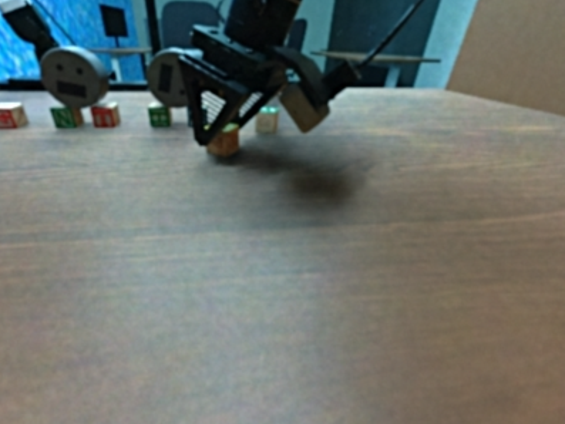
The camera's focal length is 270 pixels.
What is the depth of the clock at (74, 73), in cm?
34.2
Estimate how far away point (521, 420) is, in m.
0.094
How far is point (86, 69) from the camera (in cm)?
34.9
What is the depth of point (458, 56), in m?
0.734
